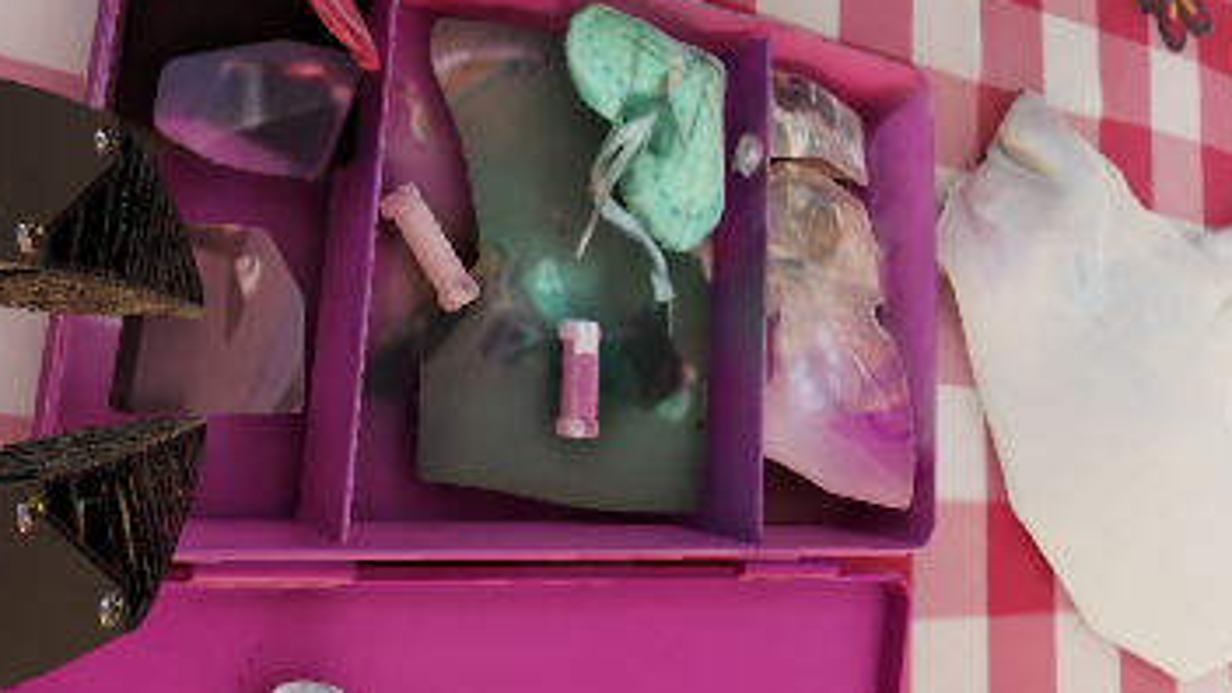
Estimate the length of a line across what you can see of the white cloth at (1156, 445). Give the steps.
Actual size ≈ 27.3 cm
Edges: (1058, 109), (1221, 664)
Size in pixels = √((1221 - 1058)² + (664 - 109)²) = 578 px
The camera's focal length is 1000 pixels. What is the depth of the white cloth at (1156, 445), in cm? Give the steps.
Depth = focal length × actual size / size in pixels = 1000 × 27.3 / 578 = 47.2 cm
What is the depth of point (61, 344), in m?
0.222
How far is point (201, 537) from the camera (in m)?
0.243
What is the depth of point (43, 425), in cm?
22.1
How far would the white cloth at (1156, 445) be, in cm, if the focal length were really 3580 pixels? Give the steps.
Depth = focal length × actual size / size in pixels = 3580 × 27.3 / 578 = 169.1 cm
